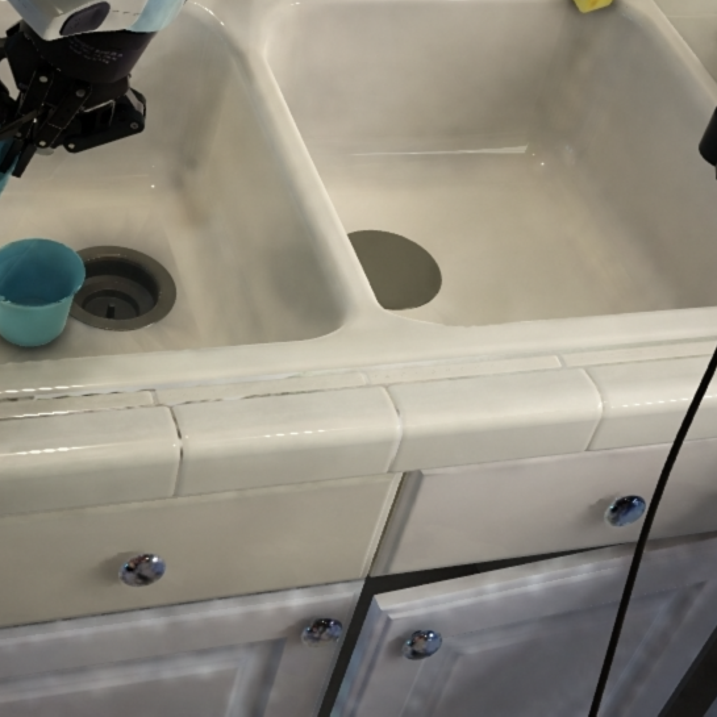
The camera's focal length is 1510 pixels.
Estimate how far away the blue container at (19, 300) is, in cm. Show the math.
Actual size ≈ 9.5 cm
Edge pixels: (6, 339), (48, 239)
Size in pixels = sqrt((48 - 6)^2 + (339 - 239)^2) = 108 px
Depth = focal length * actual size / size in pixels = 1510 * 9.5 / 108 = 132.8 cm
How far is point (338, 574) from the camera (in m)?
1.176
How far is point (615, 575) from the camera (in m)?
1.268
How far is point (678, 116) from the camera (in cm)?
142.6
